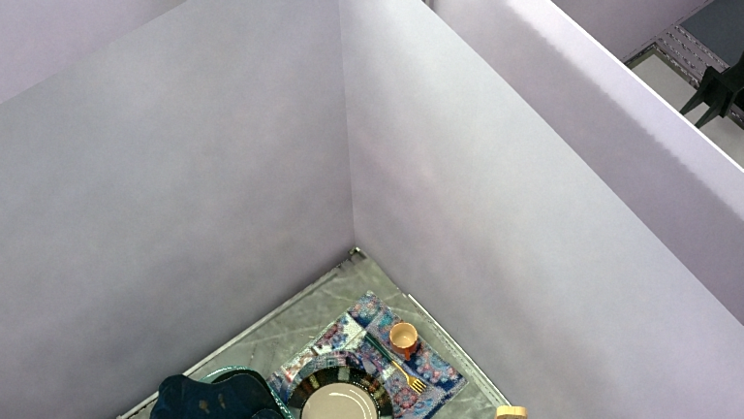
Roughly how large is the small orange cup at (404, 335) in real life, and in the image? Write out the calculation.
Real span ≈ 6.8 cm
Endpoints: (396, 352), (410, 324)
Span in pixels = √((410 − 396)² + (352 − 324)²) = 31 px
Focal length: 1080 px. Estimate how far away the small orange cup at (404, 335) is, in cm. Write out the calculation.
Distance = focal length × real span ÷ span in pixels = 1080 × 6.8 ÷ 31 = 236.9 cm
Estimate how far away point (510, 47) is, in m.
1.853
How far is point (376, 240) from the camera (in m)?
2.397
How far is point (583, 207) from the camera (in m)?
1.505
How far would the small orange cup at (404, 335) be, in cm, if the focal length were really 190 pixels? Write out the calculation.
Distance = focal length × real span ÷ span in pixels = 190 × 6.8 ÷ 31 = 41.7 cm
